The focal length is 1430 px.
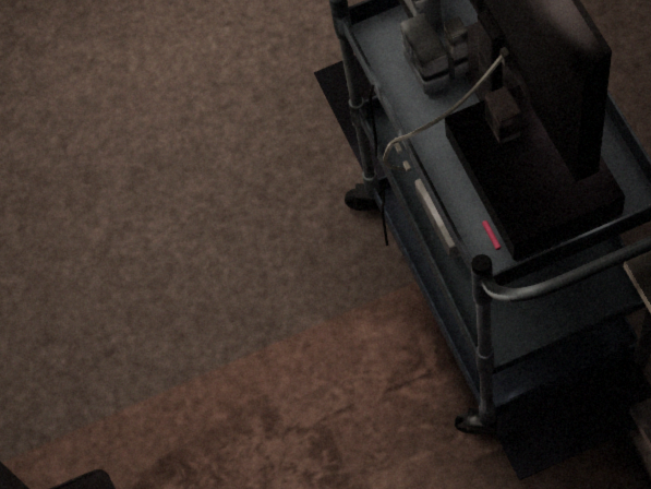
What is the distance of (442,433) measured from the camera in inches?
117.58

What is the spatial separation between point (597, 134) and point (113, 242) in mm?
1443

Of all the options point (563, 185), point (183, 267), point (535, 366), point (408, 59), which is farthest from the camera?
point (183, 267)

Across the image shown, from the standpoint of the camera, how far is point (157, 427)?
306.5cm

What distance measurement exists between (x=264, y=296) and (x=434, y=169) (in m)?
0.824

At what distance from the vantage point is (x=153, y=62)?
347.9 centimetres

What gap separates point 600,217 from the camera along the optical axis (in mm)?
2347

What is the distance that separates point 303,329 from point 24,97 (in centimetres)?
93.8

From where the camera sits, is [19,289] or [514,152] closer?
[514,152]

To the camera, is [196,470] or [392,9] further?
[196,470]

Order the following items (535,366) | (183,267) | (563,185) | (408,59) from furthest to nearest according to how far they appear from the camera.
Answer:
(183,267)
(535,366)
(408,59)
(563,185)

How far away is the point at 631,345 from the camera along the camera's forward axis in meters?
2.890

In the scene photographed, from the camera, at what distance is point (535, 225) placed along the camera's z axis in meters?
2.315

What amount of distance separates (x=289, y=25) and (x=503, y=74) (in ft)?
3.554

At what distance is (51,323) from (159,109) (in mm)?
584

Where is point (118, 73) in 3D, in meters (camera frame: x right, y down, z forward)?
(-0.502, -0.413, 3.477)

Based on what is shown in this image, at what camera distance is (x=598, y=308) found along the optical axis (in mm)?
2731

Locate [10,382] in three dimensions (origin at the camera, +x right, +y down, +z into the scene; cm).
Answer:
(-69.5, 30.4, 315.1)

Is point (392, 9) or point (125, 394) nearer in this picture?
point (392, 9)

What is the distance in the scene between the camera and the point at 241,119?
11.088 feet

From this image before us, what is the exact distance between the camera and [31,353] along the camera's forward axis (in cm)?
317.7

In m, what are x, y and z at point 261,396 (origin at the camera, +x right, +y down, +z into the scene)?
(-0.138, 0.327, 3.069)

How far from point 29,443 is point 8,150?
2.442 feet
